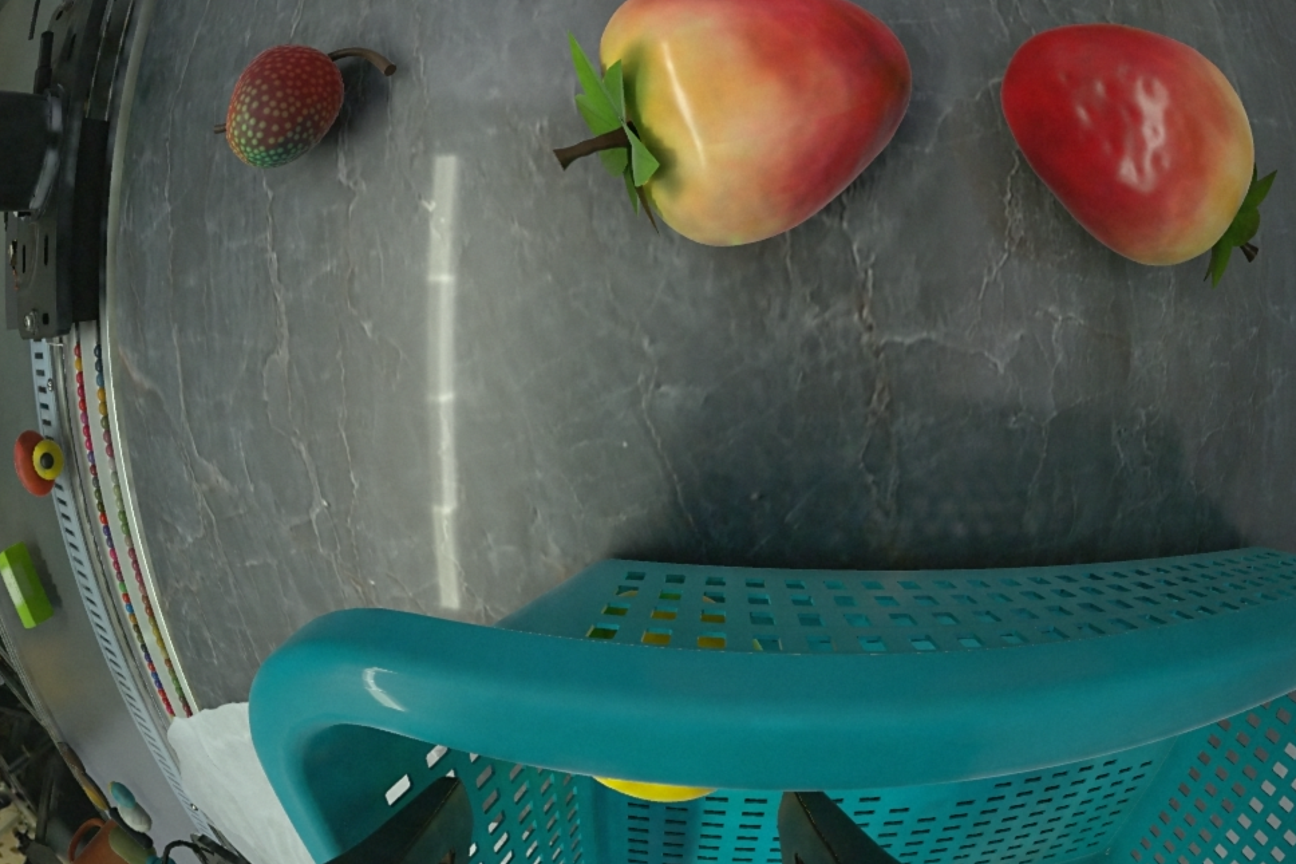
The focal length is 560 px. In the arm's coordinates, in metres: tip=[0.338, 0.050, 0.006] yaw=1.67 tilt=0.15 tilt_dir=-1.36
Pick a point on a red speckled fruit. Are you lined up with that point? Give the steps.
Red speckled fruit: at (283, 78)
Going straight down, the gripper lands at: (640, 747)
Offset right in the image ≈ -0.107 m
Offset up in the image ≈ 0.164 m
Image right, in the arm's axes = (cos(yaw), sin(yaw)) = (cos(1.67), sin(1.67)) = (-0.099, 0.995)
Image up, in the arm's axes = (-sin(yaw), cos(yaw)) = (-0.995, -0.099)
Move = offset right * image right + offset up * image up = -0.107 * (-0.099, 0.995) + 0.164 * (-0.995, -0.099) = (-0.153, -0.123) m
New position = tip + move = (0.338, 0.050) + (-0.153, -0.123) = (0.185, -0.073) m
Distance to move = sqrt((-0.153)^2 + (-0.123)^2) = 0.196 m
Lined up (within 0.02 m)? 0.196 >= 0.02, so no
